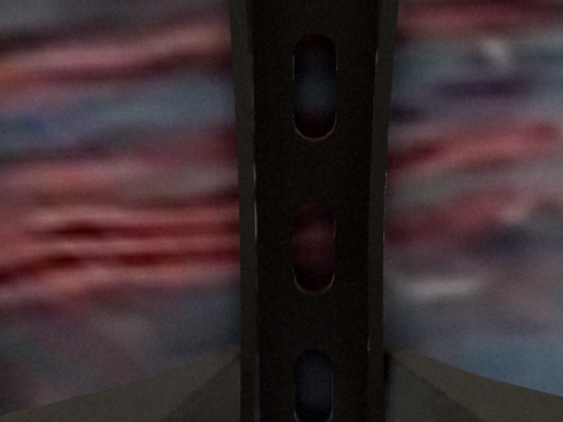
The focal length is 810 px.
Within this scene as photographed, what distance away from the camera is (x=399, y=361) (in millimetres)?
94

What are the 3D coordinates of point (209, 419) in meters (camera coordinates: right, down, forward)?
(-0.007, 0.020, 0.079)

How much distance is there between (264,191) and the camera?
0.11m

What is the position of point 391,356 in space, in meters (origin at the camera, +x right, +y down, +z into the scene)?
(0.014, 0.018, 0.100)

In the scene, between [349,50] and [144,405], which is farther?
[349,50]

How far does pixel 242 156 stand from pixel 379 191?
0.64 inches

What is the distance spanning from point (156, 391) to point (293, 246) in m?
0.04

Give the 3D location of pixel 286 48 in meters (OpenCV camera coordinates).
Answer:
(0.001, -0.020, 0.103)

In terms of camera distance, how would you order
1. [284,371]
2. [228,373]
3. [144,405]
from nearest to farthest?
[144,405]
[228,373]
[284,371]

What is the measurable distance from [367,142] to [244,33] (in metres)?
0.03

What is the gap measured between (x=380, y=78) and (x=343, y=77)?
0.050ft

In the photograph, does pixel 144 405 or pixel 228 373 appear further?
pixel 228 373

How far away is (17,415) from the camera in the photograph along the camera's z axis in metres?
0.06

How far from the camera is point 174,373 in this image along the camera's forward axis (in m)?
0.09

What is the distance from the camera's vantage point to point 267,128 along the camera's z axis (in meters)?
0.11

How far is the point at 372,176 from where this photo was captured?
93 mm

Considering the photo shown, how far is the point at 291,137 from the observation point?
0.350 feet

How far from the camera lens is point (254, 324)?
0.322 ft

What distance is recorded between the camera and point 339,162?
0.353 feet

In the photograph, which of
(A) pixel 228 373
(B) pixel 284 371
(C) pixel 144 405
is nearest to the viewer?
(C) pixel 144 405

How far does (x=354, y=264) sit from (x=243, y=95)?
3.3 centimetres

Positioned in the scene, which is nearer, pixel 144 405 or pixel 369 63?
pixel 144 405

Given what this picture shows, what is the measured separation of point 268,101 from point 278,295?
0.03 meters
